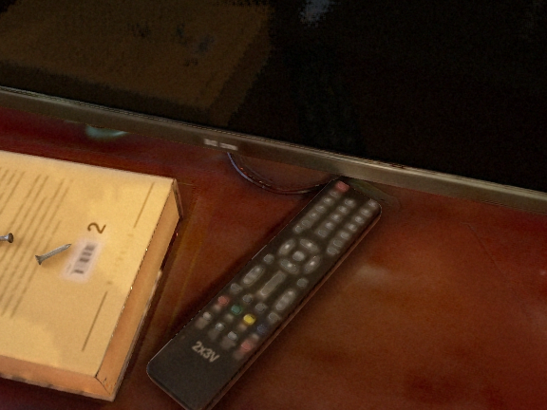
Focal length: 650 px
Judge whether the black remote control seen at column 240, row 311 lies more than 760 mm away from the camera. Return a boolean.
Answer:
False
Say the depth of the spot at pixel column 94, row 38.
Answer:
Its depth is about 438 mm.
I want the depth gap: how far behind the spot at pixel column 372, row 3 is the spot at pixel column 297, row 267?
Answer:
96 mm more distance.
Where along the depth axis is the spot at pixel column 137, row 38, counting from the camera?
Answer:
Roughly 427 mm from the viewpoint.
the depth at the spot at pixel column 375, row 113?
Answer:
Looks like 420 mm.
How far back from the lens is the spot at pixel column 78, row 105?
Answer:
About 491 mm.
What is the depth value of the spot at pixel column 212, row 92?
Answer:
Maybe 446 mm.
